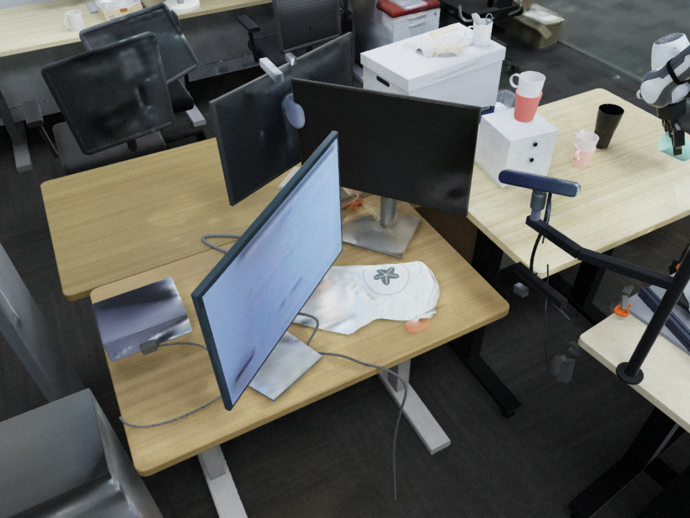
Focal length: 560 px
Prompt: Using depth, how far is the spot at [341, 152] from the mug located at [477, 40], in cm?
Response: about 93 centimeters

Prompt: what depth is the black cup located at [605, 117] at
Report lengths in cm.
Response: about 178 centimeters

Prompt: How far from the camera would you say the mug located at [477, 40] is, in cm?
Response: about 219 centimeters

